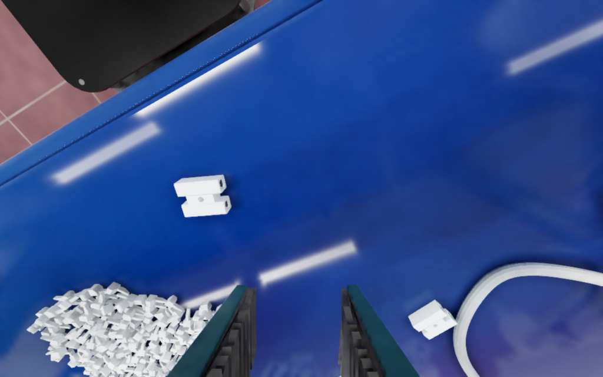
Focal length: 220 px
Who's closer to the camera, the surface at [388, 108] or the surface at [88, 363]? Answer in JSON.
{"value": "surface at [388, 108]"}
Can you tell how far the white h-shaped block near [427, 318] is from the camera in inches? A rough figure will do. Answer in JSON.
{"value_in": 5}
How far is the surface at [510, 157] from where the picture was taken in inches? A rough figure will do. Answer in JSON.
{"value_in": 4}
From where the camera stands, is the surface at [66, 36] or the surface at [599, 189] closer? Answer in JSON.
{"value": "surface at [599, 189]"}
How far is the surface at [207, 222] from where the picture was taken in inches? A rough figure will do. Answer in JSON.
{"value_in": 4}
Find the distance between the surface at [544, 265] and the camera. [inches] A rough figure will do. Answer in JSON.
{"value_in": 5}
